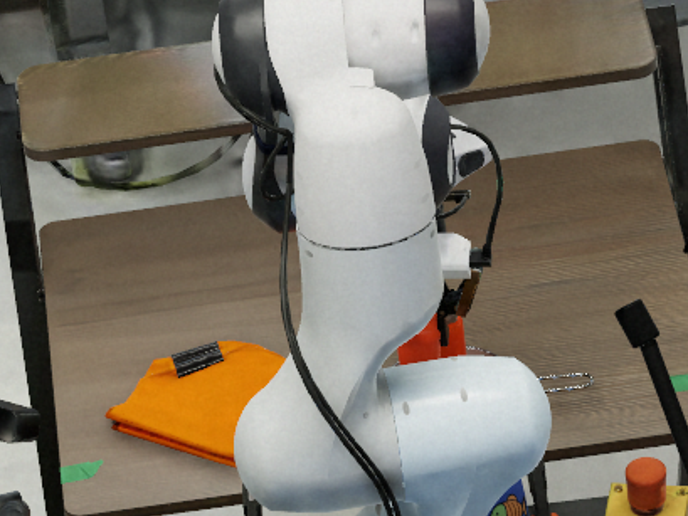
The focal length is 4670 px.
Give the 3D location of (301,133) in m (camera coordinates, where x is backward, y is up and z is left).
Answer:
(-3.642, 0.097, 0.033)

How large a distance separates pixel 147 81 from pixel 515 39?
368mm

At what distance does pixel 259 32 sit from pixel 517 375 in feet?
1.148

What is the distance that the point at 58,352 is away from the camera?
4.530 m

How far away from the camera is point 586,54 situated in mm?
4608

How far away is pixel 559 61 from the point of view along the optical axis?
4.603 metres

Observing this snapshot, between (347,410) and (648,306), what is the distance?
85.3 centimetres

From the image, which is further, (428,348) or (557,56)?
(557,56)

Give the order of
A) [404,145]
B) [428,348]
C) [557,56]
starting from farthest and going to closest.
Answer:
[557,56], [428,348], [404,145]

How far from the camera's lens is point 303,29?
3662 millimetres

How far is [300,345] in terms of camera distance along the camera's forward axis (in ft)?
12.213

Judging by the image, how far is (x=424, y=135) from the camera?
4053 millimetres

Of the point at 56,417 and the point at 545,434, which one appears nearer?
the point at 545,434

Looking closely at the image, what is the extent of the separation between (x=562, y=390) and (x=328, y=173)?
80.8cm

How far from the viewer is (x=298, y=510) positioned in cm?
375.6

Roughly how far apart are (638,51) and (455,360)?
912mm

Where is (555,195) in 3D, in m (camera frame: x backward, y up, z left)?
(-4.649, 0.062, -0.211)

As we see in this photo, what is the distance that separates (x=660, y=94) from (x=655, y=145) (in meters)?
0.054

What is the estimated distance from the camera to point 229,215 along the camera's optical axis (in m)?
4.672

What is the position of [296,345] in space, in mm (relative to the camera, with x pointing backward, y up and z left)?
(-3669, -69, 37)

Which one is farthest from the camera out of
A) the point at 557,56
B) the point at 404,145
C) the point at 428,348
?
the point at 557,56

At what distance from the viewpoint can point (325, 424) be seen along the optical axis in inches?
145.97

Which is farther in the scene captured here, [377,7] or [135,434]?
[135,434]
